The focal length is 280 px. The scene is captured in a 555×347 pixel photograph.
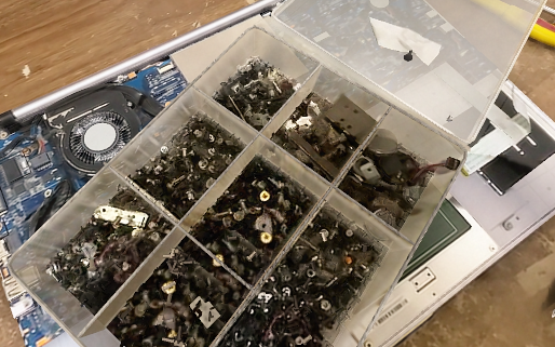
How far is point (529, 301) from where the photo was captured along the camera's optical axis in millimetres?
175

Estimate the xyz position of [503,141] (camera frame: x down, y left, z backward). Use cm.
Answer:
(-2.1, -14.9, -20.4)

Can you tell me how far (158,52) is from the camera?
19.4 cm

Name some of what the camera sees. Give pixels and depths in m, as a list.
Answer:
- small metal bracket (205, 316): 0.130 m

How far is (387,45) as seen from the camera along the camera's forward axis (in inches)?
7.90

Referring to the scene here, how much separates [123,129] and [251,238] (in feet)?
0.355

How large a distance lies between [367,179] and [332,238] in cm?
3.9

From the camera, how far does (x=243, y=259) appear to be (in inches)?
5.54

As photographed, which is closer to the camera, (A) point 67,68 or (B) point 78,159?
(B) point 78,159

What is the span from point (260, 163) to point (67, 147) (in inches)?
4.68

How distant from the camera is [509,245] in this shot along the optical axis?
0.578 feet

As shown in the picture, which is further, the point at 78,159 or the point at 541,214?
the point at 541,214

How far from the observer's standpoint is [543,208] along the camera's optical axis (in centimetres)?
19.0

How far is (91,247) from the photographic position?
13.4 cm

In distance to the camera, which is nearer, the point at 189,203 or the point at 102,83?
the point at 189,203

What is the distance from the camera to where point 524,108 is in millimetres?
217

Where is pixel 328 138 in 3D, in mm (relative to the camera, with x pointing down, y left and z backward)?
(-20, -30, -176)

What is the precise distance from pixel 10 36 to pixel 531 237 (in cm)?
39.4
